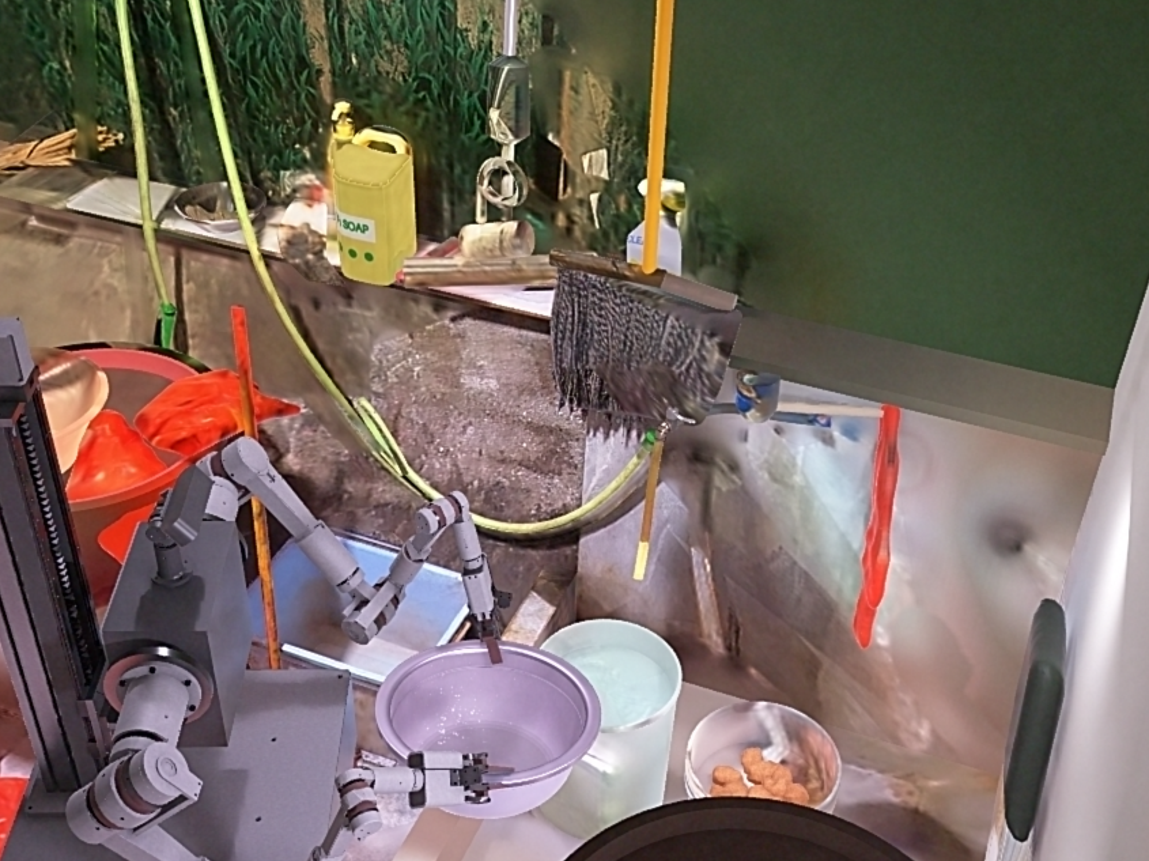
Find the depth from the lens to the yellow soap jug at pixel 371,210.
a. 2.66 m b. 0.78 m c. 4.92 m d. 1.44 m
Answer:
a
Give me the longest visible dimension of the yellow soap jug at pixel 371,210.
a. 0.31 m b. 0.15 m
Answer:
a
